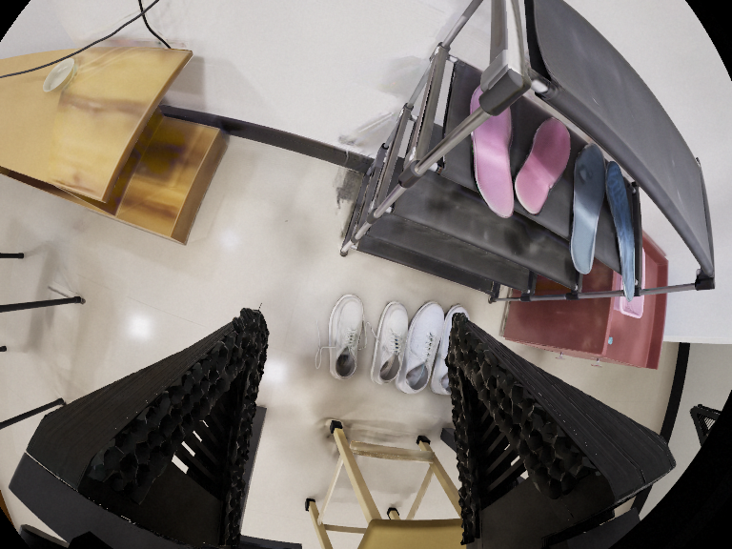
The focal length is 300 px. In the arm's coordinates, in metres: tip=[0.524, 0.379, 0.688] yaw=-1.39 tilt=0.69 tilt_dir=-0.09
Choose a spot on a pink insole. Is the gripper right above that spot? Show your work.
Pink insole: pixel (488, 172)
Where the gripper would land: (305, 302)
Gap right in the image ≈ 0.204 m
Gap up in the image ≈ 0.176 m
Image right, in the arm's axes = (cos(yaw), sin(yaw)) = (cos(-1.39), sin(-1.39)) = (0.180, -0.984)
Image up, in the arm's axes = (-sin(yaw), cos(yaw)) = (0.984, 0.180)
Move = gap right · image right + gap up · image up = 0.204 · (0.180, -0.984) + 0.176 · (0.984, 0.180) = (0.210, -0.169) m
Goal = tip + move = (0.524, 0.379) + (0.210, -0.169) = (0.734, 0.210) m
Distance to move = √(0.210² + (-0.169)²) = 0.270 m
Lined up (within 0.02 m)? 0.270 ≥ 0.02, so no
